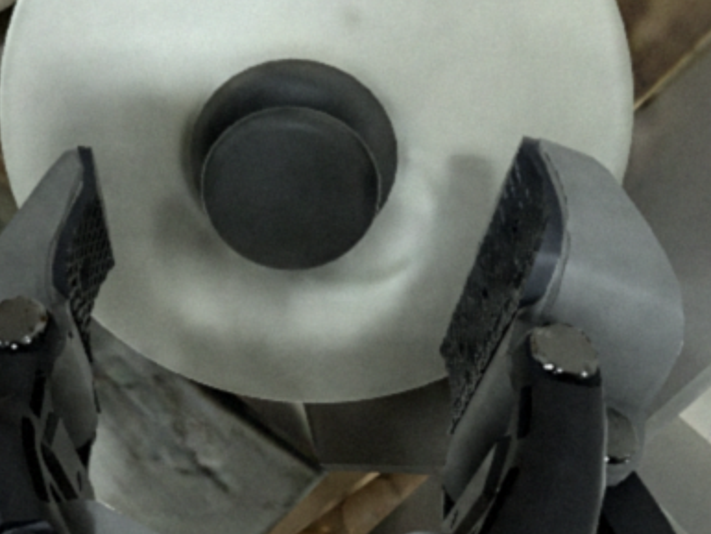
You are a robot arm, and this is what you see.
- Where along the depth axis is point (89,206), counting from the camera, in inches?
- Point (89,206) sits about 4.1 in away.
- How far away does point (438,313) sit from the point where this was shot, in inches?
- Depth: 6.7 in.
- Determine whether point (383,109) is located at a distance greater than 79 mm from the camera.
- Yes.
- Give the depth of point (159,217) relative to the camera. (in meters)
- Close to 0.152 m.
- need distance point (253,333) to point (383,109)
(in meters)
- Around 0.069 m.
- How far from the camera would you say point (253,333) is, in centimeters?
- Its depth is about 17.1 cm.
